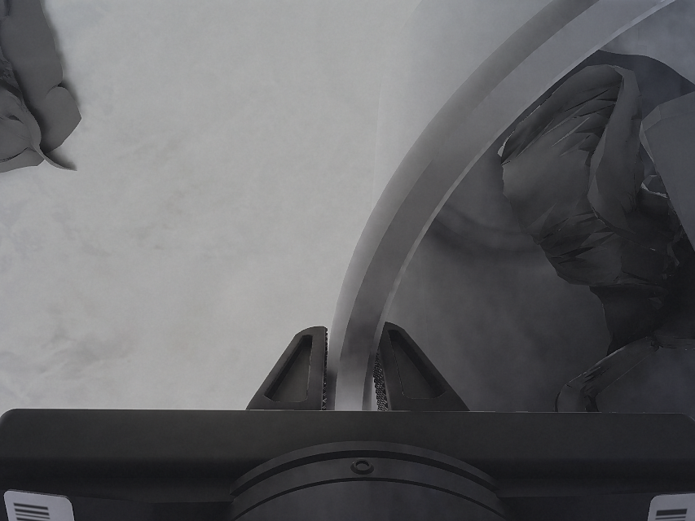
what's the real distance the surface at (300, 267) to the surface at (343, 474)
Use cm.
Somewhere around 60.5 cm.
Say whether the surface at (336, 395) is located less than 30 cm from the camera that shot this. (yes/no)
yes
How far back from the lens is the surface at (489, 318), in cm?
It's roughly 35.4 cm from the lens.
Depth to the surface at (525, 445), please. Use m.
0.103 m.
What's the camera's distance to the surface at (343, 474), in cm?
Close to 9.0 cm.
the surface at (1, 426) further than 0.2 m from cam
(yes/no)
no
